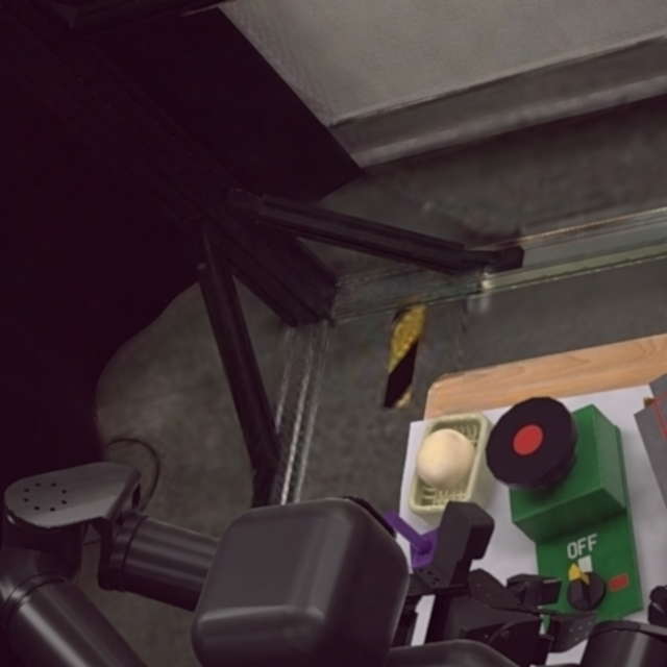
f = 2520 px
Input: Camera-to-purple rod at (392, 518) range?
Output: 8.9 feet
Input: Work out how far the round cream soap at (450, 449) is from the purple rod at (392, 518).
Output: 0.4 feet
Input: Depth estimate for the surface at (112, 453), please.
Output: 13.5 feet
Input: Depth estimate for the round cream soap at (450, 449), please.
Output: 9.1 feet
